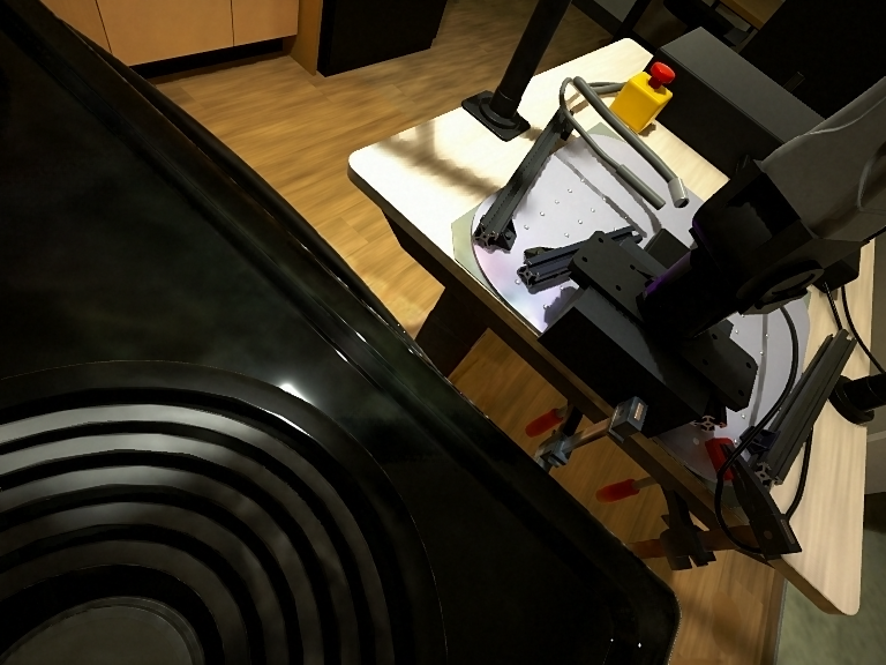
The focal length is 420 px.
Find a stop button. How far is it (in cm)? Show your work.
Pixel: (632, 112)
Opposite edges: (628, 80), (662, 108)
Size in the image = sqrt((662 - 628)^2 + (108 - 80)^2) = 44 px
True size: about 7.2 cm
Depth = focal length * true size / size in the image = 420 * 7.2 / 44 = 68.7 cm
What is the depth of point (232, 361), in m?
0.19
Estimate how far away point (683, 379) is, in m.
0.37
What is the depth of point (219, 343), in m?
0.20
